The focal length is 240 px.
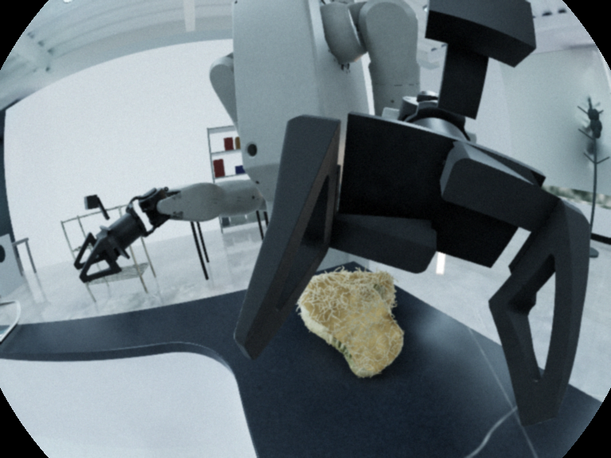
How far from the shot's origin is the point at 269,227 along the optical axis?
6.0cm

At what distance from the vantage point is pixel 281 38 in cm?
33.1

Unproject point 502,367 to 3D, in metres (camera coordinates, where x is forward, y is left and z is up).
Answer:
(0.099, -0.130, -0.092)

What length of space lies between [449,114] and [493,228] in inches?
3.14

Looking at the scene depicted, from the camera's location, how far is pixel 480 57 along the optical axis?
6.4cm

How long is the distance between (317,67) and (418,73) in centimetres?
23.2

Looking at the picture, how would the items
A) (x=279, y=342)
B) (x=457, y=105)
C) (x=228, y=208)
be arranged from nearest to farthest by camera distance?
(x=457, y=105), (x=279, y=342), (x=228, y=208)

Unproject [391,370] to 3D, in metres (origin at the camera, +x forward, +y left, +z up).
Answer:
(0.128, -0.056, -0.092)

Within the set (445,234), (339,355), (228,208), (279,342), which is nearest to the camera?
(445,234)

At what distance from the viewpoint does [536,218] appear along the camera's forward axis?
6.5cm

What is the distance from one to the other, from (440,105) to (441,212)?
5.4 cm

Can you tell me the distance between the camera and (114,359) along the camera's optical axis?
0.492ft

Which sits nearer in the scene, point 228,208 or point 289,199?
point 289,199

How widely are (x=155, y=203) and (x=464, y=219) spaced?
49.2 cm

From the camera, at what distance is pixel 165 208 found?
41.6 cm

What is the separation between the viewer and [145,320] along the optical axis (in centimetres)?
20.2

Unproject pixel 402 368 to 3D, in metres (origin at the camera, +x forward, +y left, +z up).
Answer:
(0.128, -0.064, -0.091)

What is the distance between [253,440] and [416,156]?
165mm

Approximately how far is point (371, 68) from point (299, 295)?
50.9 centimetres

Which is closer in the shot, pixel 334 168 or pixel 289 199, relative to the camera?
pixel 289 199

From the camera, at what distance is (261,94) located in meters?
0.383

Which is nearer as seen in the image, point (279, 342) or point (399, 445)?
point (399, 445)

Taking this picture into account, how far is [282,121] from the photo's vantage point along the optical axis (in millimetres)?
379
